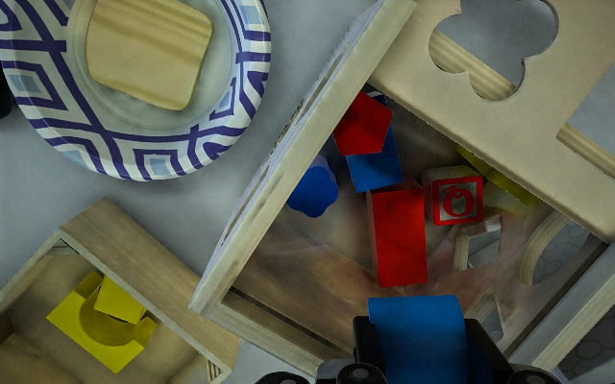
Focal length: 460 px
What's the depth to the yellow block at x=77, y=318 in m? A rough figure will do. 0.30
Check if the spot at pixel x=570, y=265 is closer to camera than the letter cube at x=459, y=197. (yes/no) yes
How far away from the viewer does the spot at pixel x=105, y=150 sit in m? A rough figure will do. 0.28
please estimate depth for the spot at pixel x=148, y=255
I need it in m. A rough figure will do. 0.30
